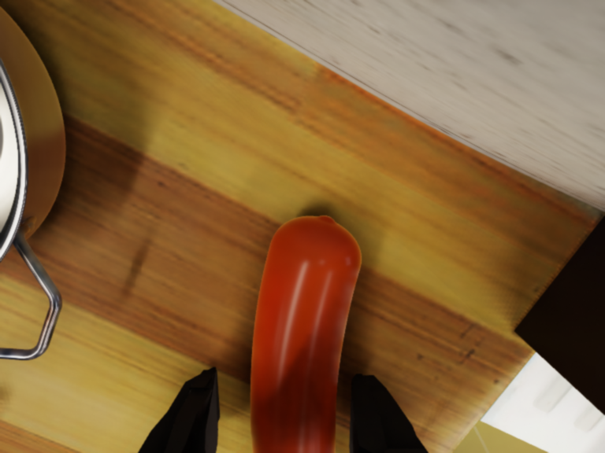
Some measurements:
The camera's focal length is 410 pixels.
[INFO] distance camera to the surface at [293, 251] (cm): 10.8
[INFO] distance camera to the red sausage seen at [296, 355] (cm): 11.3
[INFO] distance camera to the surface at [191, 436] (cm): 11.6
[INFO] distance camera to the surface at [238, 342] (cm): 14.4
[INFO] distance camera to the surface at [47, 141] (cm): 10.9
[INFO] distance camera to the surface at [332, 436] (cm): 13.0
